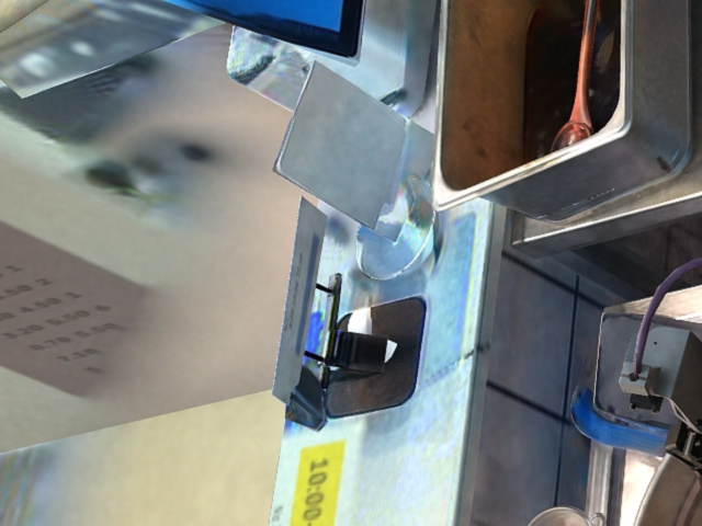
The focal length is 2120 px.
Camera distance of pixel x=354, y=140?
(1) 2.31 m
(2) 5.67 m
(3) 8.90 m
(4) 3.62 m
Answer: (1) 2.31 m
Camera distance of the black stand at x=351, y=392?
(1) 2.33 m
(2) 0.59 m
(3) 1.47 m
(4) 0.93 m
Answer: (1) 2.33 m
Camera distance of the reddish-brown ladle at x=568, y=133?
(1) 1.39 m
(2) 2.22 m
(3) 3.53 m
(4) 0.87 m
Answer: (2) 2.22 m
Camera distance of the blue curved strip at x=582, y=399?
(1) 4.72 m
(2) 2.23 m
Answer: (2) 2.23 m
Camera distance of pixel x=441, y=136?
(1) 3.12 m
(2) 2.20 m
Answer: (2) 2.20 m
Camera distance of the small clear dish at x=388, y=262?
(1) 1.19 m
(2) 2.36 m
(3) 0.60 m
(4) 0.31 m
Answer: (2) 2.36 m
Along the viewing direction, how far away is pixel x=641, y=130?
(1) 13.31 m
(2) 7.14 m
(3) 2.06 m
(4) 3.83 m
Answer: (3) 2.06 m
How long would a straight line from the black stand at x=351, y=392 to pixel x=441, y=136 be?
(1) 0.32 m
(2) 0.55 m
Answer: (1) 0.32 m
